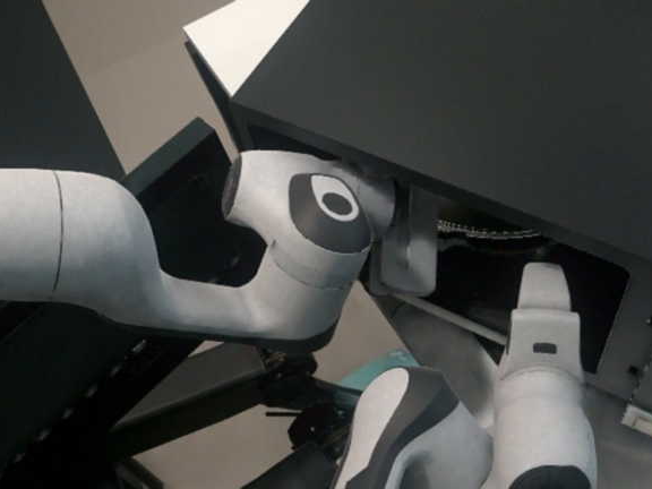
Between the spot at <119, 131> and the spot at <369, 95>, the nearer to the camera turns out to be the spot at <369, 95>.
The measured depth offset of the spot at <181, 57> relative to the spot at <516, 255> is 1.42 m.
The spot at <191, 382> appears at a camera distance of 1.30 m.
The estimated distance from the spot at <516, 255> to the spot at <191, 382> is 0.56 m.
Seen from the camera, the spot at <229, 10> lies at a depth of 1.44 m.
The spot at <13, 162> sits 2.35 m from the camera.
